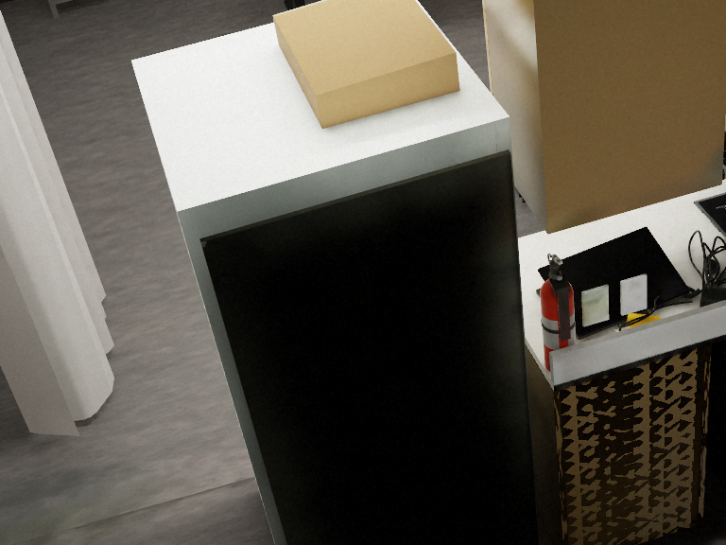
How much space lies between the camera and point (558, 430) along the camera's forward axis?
3.222 m

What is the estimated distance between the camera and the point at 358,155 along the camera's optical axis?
102.10 inches

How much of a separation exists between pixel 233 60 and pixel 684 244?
1.434m

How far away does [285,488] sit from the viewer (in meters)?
3.105

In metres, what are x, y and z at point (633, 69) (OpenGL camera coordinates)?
(0.595, 0.445, -2.604)

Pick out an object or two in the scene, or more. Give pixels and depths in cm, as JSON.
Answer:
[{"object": "fire extinguisher", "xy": [557, 286], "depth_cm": 295.8}, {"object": "cardboard box", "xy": [420, 63], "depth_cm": 267.0}]

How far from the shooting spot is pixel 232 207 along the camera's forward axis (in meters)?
2.559

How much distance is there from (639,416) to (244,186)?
54.19 inches

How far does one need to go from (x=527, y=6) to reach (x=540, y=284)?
3.705ft

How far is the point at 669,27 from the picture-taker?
8.417 feet

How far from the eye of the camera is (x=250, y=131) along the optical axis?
8.959 ft

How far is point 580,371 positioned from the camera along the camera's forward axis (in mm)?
3107

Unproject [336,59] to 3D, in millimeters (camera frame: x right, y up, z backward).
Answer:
(-63, 495, -2753)

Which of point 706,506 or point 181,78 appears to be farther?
point 706,506

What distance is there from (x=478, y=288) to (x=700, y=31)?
783 mm

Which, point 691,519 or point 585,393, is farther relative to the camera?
point 691,519

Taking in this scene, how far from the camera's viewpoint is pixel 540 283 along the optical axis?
11.288ft

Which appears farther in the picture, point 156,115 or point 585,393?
point 585,393
